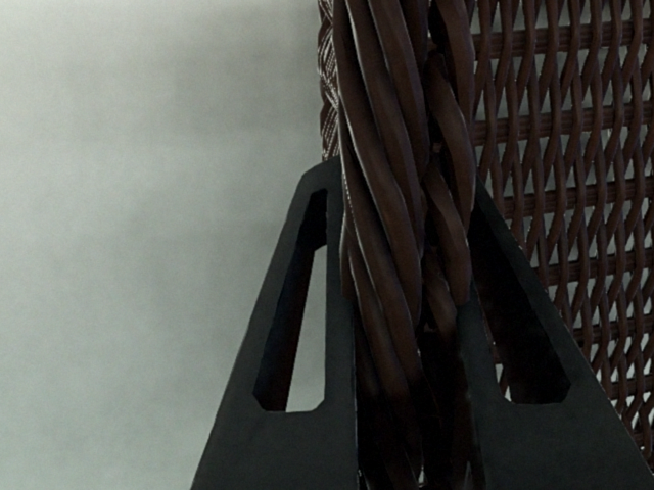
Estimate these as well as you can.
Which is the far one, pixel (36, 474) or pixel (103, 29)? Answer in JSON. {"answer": "pixel (36, 474)"}
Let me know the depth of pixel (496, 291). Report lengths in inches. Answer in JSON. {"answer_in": 4.2}
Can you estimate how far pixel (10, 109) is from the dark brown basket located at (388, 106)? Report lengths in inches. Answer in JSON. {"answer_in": 5.8}
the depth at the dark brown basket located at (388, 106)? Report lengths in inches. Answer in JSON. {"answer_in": 3.2}
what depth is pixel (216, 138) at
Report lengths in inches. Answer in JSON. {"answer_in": 8.3}
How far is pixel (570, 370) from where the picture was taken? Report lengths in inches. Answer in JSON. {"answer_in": 3.3}
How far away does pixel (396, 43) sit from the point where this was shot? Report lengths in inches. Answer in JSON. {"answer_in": 3.1}
